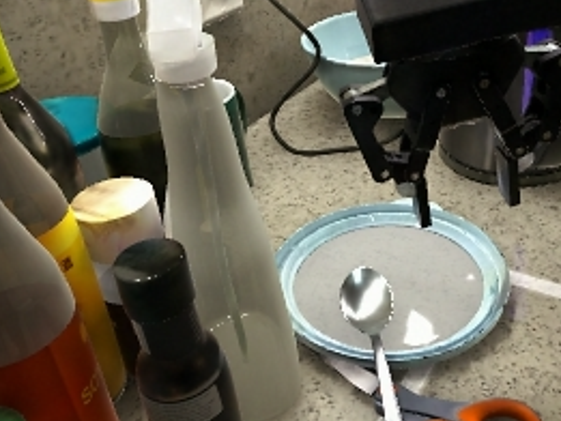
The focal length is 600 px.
(1) Work out how far point [1, 91] is from the camera's viewpoint.
Solution: approx. 363 mm
(2) Find the distance between the orange handled scissors located at [465, 419] and the camera.
Solution: approx. 361 mm
(3) Next: point [269, 102] or the metal spoon located at [355, 293], which is closer to the camera?
Solution: the metal spoon located at [355, 293]
(4) What's the 3D distance point [269, 102] to the metal spoon located at [355, 293]?
Solution: approx. 382 mm
(5) I need the actual distance from point [450, 114] to the orange handled scissors located at [465, 419], not the on-screen one.
Solution: approx. 183 mm
(6) What distance is there between point [297, 166] and point [497, 314]?
Solution: approx. 301 mm
(7) Based on this photo, what's the distance between point [1, 91] and point [157, 13]?
Solution: approx. 143 mm
(8) For my depth test, please say which of point [547, 69] and point [497, 314] is the farther object.
Solution: point [497, 314]
